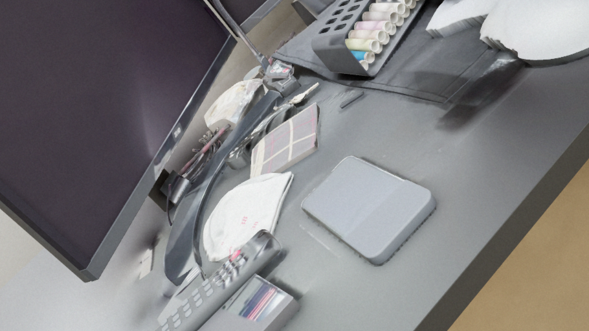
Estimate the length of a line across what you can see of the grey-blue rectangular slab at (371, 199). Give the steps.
Real size ~ 8.6 cm
Edges: (341, 240), (392, 173)
Size in the image = sqrt((392 - 341)**2 + (240 - 173)**2) = 84 px
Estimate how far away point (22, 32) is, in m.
0.70
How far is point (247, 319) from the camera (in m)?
0.57
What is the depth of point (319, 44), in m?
0.83
